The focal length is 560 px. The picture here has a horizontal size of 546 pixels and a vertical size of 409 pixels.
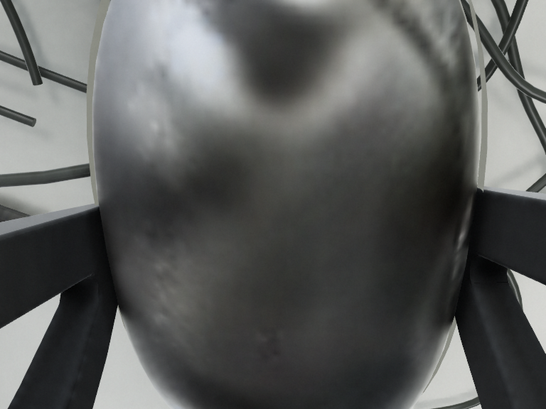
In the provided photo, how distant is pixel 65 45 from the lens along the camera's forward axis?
0.15 metres

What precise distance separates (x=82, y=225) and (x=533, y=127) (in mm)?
115

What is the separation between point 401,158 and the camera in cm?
7.0

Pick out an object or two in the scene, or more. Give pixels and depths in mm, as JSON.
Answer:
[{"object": "thin black cord", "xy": [512, 74], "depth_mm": 131}]

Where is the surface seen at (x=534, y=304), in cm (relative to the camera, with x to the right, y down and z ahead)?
(8.1, 3.1, 17.3)

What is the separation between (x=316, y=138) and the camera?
6.8cm

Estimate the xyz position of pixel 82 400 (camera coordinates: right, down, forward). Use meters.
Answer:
(-0.028, 0.028, 0.081)

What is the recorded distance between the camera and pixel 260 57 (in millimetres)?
67

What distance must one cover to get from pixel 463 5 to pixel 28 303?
0.361ft

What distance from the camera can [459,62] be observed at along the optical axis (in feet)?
0.23

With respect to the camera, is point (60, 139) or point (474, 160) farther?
point (60, 139)

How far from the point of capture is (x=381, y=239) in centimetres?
7.3

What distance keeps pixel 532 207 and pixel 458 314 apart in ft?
0.10

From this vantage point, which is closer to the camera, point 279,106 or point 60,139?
point 279,106

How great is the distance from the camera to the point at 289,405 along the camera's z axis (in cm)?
8.8

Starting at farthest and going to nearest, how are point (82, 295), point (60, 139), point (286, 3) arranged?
point (60, 139) → point (82, 295) → point (286, 3)

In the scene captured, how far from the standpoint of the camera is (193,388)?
3.57 inches

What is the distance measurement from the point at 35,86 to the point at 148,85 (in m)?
0.10
